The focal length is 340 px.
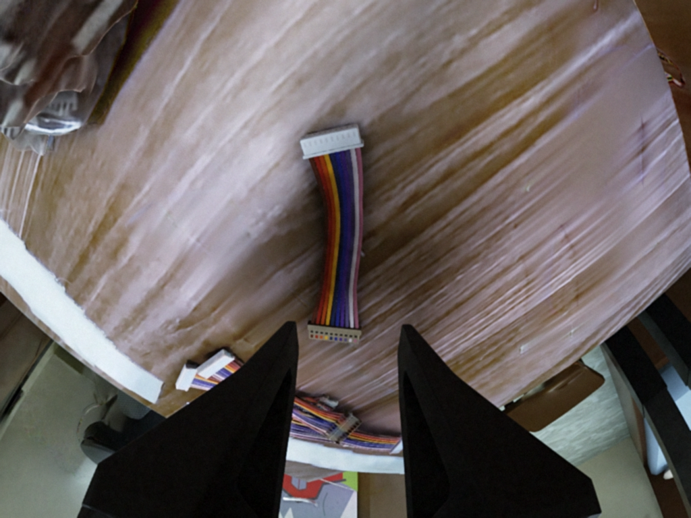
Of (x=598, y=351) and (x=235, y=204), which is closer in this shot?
(x=235, y=204)

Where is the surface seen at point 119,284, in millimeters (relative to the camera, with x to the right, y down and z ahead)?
(-128, 15, 163)

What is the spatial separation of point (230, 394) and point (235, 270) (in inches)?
3.94

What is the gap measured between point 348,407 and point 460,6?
23.1 centimetres

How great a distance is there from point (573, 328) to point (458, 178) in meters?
0.13

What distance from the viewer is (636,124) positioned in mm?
108

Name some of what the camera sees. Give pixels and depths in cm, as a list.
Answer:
- multicolored wire connector [347, 212]: 13.5 cm

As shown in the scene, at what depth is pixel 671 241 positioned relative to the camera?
0.14 metres

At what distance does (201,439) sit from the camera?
0.05 metres

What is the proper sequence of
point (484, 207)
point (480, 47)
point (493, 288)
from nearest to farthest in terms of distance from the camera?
point (480, 47) → point (484, 207) → point (493, 288)

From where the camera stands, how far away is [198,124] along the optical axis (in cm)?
11.8

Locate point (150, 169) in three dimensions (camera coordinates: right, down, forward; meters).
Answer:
(-0.085, -0.039, 0.128)

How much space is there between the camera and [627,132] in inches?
4.37

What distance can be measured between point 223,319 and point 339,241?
0.08m

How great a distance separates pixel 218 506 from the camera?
42mm

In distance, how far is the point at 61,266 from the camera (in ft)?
0.52

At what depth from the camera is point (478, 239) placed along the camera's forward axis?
145 millimetres
